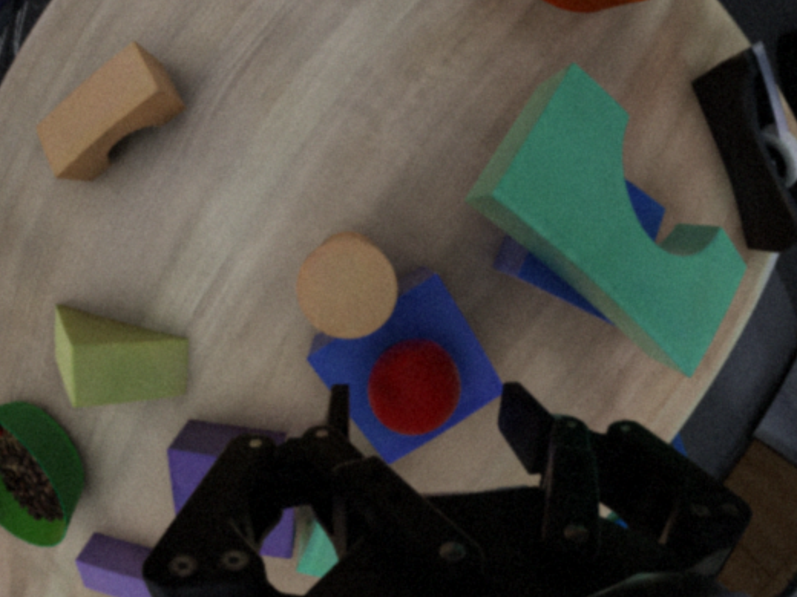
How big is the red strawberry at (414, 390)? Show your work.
Real span ≈ 4.3 cm
Edge pixels: (414, 338), (414, 434)
Span in the image = 434 − 338 = 96 px
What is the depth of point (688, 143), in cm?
20.5
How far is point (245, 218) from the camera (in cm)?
21.6
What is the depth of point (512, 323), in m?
0.235
